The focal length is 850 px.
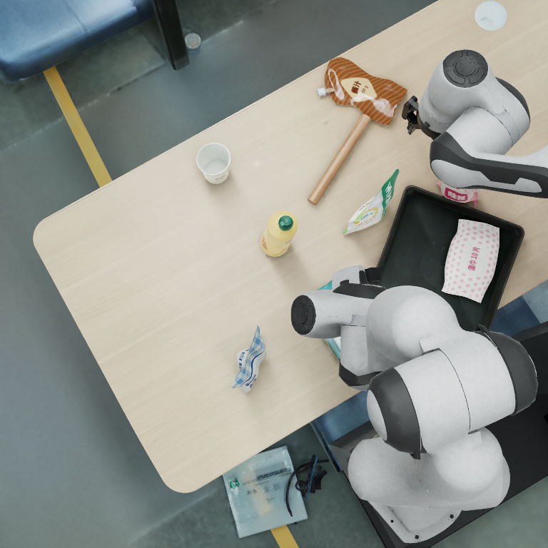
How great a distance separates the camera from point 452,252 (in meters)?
1.881

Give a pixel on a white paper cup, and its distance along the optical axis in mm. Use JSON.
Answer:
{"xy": [213, 164], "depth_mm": 1937}

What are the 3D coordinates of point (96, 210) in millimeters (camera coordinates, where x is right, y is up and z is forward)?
(-403, 145, 1924)

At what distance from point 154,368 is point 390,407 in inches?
36.34

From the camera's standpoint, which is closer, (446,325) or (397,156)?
(446,325)

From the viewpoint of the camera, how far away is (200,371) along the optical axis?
185.9cm

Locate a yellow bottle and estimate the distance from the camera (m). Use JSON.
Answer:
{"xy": [280, 242], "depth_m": 1.749}

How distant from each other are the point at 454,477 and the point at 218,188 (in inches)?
40.61

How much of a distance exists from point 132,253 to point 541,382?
3.320ft

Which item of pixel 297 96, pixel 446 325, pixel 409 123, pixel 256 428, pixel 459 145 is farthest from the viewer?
pixel 297 96

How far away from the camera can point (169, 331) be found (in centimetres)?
187.5

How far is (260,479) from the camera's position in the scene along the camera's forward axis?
2.527m

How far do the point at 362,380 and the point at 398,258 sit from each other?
58.9 centimetres

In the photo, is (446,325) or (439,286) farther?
(439,286)

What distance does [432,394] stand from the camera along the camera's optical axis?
1.031 m

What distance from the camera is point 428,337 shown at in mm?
1095

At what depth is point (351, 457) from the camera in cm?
135.9

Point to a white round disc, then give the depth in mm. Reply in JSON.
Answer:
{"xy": [489, 11], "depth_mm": 2010}

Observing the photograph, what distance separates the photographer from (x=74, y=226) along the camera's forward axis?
191.7 cm

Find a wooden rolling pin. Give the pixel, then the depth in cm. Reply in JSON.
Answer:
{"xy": [358, 130], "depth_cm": 193.2}

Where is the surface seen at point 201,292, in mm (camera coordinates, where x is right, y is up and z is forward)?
(-162, -41, 1890)

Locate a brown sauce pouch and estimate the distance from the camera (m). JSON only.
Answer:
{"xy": [364, 90], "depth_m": 1.958}
